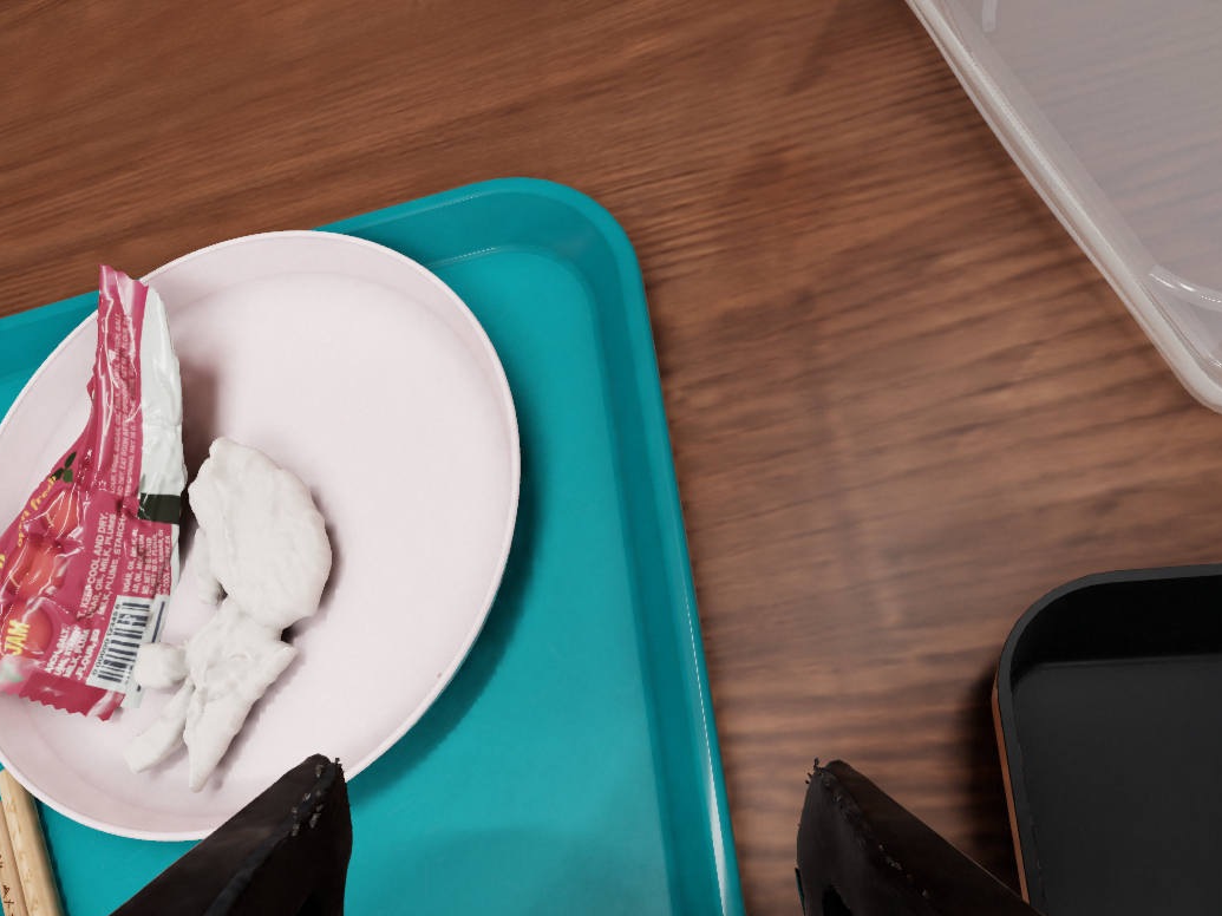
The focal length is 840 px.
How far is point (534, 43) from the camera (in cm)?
30.1
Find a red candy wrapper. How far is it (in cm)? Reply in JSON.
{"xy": [70, 553], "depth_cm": 24.1}
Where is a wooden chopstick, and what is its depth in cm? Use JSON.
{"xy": [32, 874], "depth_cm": 24.0}
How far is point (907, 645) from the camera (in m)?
0.208
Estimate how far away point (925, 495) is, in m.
0.218
